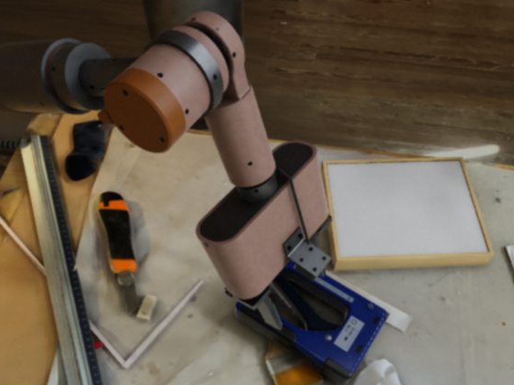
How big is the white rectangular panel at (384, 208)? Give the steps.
Real size: about 20.5 cm
Edge pixels: (333, 210), (473, 205)
Size in the image = sqrt((473 - 333)^2 + (210 - 205)^2) = 140 px
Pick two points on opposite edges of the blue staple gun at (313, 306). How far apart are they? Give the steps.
Real size: about 11.2 cm
Edge pixels: (288, 350), (331, 278)
Size in the image = sqrt((331 - 288)^2 + (350 - 278)^2) = 84 px
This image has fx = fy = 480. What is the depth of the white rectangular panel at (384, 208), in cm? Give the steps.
Distance = focal length * real size / size in the image = 480 * 20.5 / 140 = 70.3 cm
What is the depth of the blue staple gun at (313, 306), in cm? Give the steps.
Distance = focal length * real size / size in the image = 480 * 11.2 / 84 = 64.0 cm
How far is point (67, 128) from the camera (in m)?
0.80
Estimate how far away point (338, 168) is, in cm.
73.2
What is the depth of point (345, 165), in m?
0.73
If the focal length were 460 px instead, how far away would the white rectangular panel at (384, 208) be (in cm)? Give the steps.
Distance = focal length * real size / size in the image = 460 * 20.5 / 140 = 67.4 cm
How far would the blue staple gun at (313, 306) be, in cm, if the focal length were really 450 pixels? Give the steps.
Distance = focal length * real size / size in the image = 450 * 11.2 / 84 = 60.0 cm
